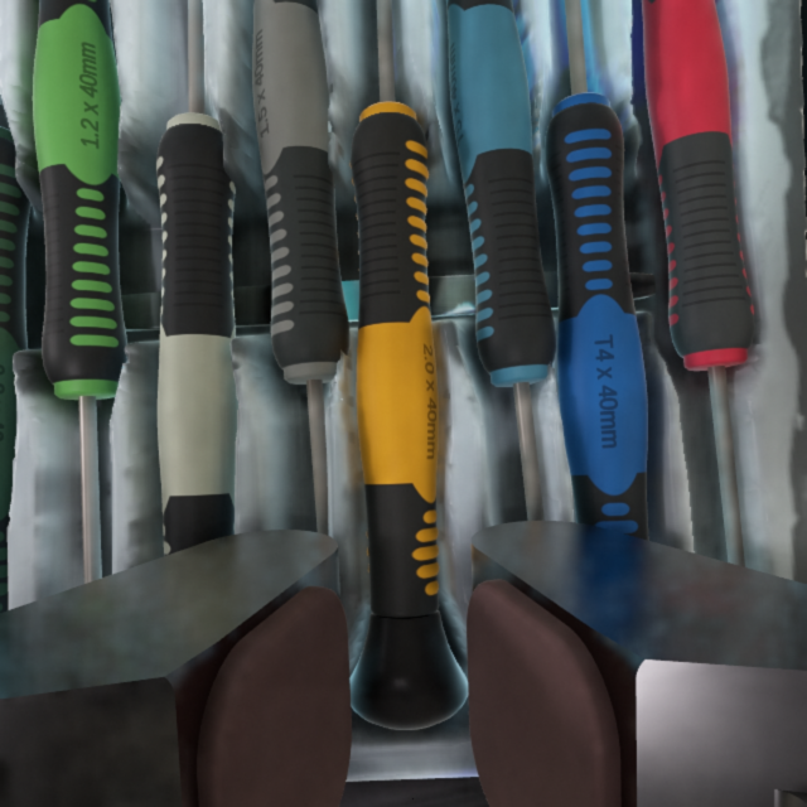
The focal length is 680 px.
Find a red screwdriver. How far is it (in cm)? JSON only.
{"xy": [672, 91], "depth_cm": 11.3}
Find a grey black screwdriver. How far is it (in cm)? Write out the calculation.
Position in the image: (322, 323)
Endpoints: (272, 269), (338, 264)
Apparent span = √((338 − 272)² + (269 − 264)²) = 66 px
Real span ≈ 1.1 cm
Depth = focal length × real span ÷ apparent span = 680 × 1.1 ÷ 66 = 11.3 cm
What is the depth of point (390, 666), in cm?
10.3
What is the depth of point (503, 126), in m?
0.111
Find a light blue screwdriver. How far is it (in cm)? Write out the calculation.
Position in the image: (501, 251)
Endpoints: (474, 262), (540, 255)
Apparent span = √((540 − 474)² + (262 − 255)²) = 66 px
Real span ≈ 1.1 cm
Depth = focal length × real span ÷ apparent span = 680 × 1.1 ÷ 66 = 11.3 cm
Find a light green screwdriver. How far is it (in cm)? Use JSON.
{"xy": [80, 174], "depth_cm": 11.3}
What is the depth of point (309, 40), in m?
0.114
